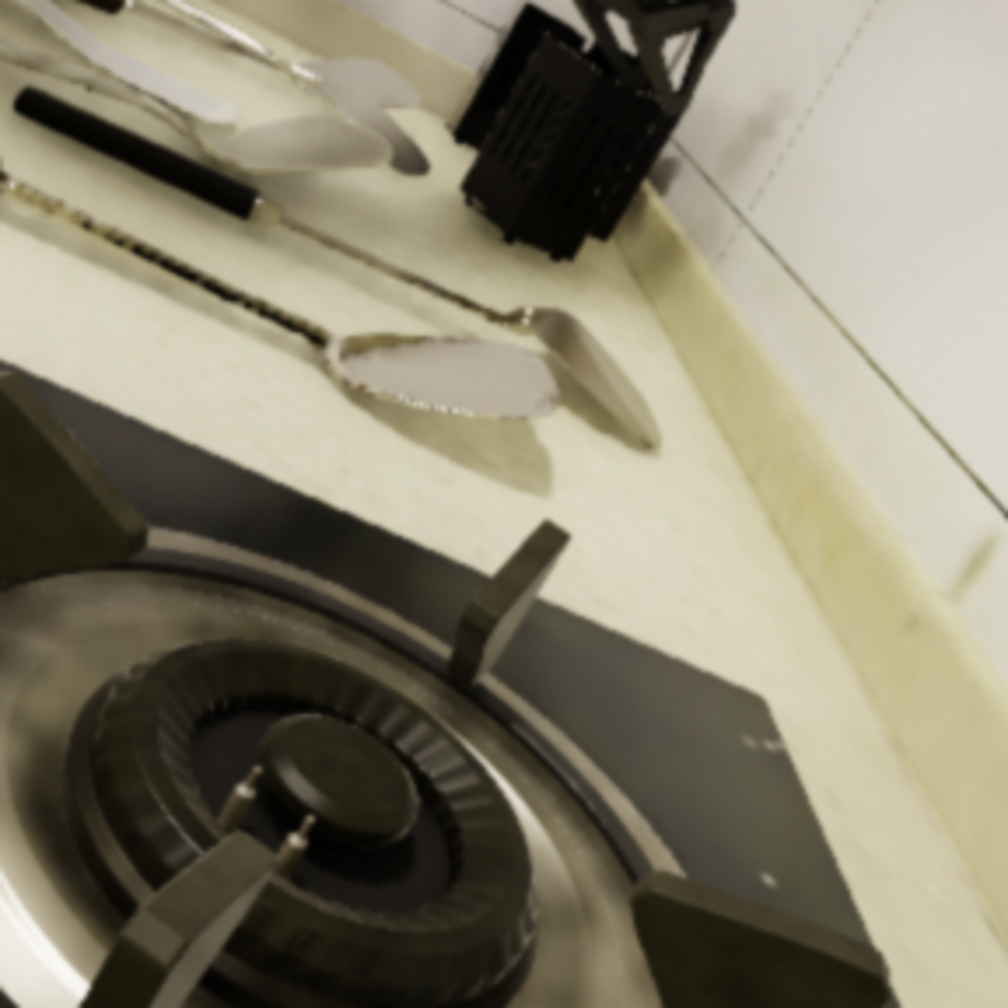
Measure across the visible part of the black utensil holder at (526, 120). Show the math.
Real size ≈ 9.7 cm
Edge pixels: (497, 118), (615, 185)
Size in the image = √((615 − 497)² + (185 − 118)²) = 136 px
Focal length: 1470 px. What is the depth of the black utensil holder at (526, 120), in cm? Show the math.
Depth = focal length × real size ÷ size in the image = 1470 × 9.7 ÷ 136 = 104.8 cm
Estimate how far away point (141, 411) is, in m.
0.498
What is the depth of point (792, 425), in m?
0.763
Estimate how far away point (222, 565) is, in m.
0.403
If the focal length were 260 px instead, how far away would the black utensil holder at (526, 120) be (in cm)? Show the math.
Depth = focal length × real size ÷ size in the image = 260 × 9.7 ÷ 136 = 18.5 cm
